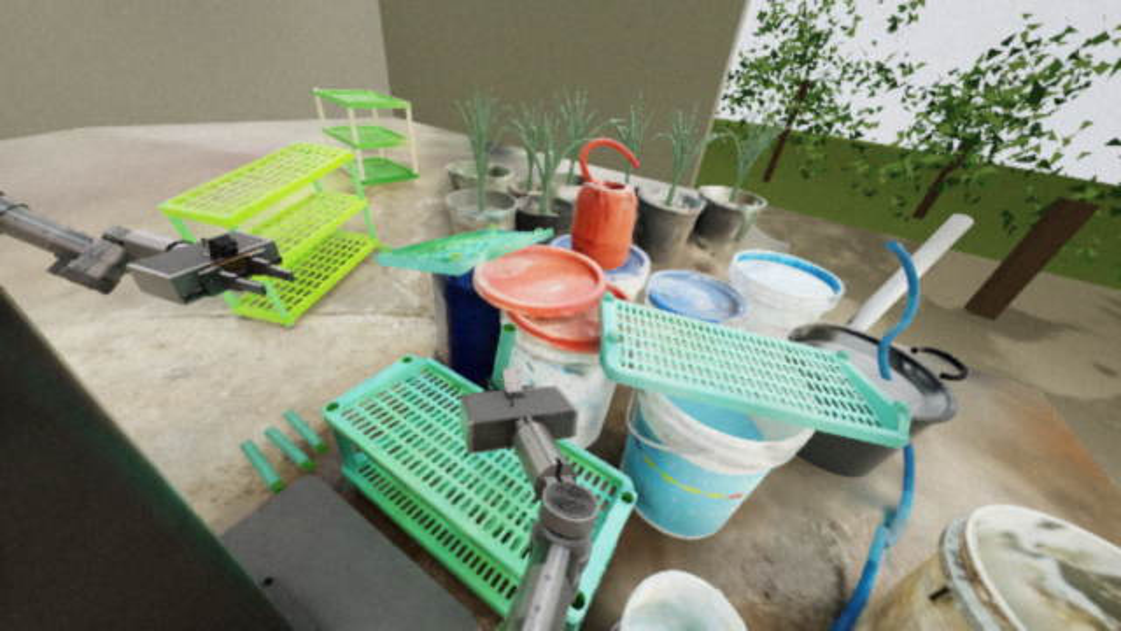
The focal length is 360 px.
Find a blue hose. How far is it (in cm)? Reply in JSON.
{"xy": [881, 531], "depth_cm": 82.5}
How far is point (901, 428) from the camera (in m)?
0.617
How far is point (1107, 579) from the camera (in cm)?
52.0
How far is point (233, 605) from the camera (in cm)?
36.1
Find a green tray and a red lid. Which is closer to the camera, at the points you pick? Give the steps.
Green tray: pixel (894, 423), depth ~ 62.6 cm
Red lid: pixel (515, 272), depth ~ 88.6 cm
Depths: 62.6 < 88.6
Closer to the camera: green tray
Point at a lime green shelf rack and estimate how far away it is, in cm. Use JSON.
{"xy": [281, 316], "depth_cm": 116.4}
